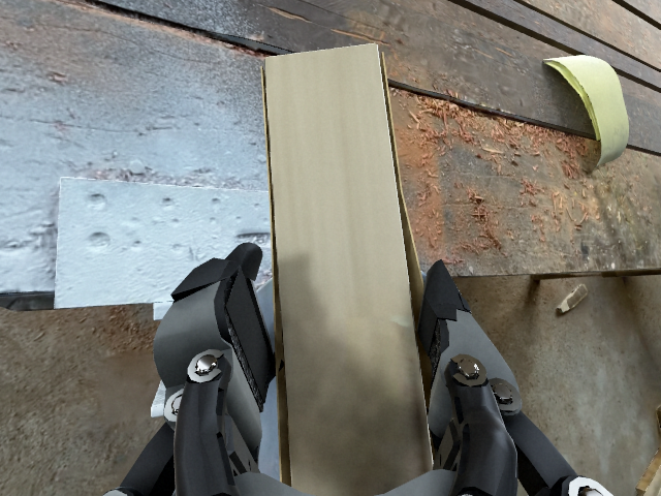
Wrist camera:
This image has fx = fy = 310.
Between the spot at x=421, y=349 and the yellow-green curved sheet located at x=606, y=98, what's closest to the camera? the spot at x=421, y=349
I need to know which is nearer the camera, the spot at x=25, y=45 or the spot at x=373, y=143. the spot at x=373, y=143
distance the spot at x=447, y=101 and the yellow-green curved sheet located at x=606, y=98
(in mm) around 339 mm
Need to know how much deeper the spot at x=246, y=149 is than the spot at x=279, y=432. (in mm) around 178 mm
